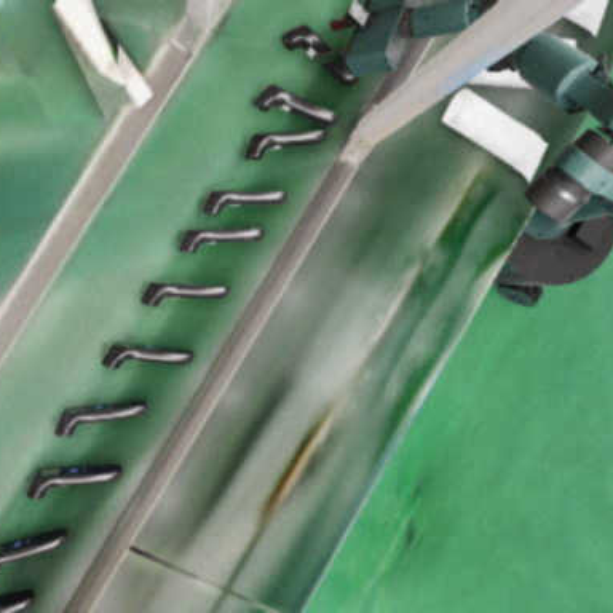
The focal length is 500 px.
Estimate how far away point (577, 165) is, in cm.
55.9
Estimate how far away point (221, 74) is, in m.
0.892
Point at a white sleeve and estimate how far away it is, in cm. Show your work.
Pixel: (506, 142)
Edges: (451, 101), (539, 162)
Span in the image = √((539 - 451)² + (162 - 101)²) = 107 px
Actual span ≈ 20.9 cm
Depth = focal length × actual span / span in the image = 500 × 20.9 / 107 = 97.7 cm
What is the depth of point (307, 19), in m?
0.916
